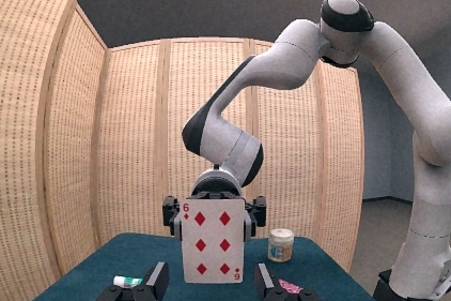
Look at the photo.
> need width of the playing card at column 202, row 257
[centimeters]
Something like 5.5 centimeters.
